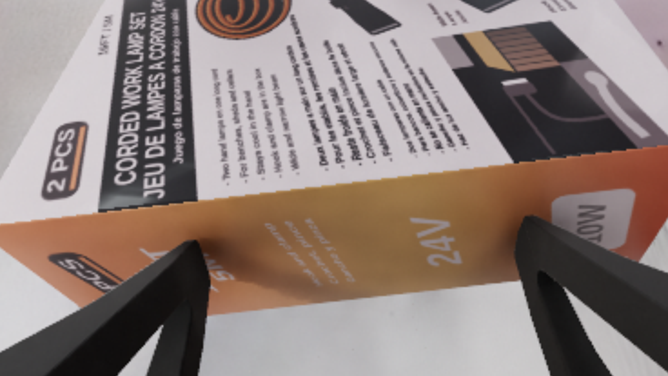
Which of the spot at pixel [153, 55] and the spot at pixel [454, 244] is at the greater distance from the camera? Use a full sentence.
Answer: Between the spot at pixel [454, 244] and the spot at pixel [153, 55], the one that lies farther from the camera is the spot at pixel [153, 55].
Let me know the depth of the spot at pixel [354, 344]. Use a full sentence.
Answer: In camera coordinates, the spot at pixel [354, 344] has a depth of 0.246 m.
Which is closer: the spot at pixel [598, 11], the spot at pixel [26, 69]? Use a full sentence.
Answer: Between the spot at pixel [598, 11] and the spot at pixel [26, 69], the one more in the foreground is the spot at pixel [598, 11].
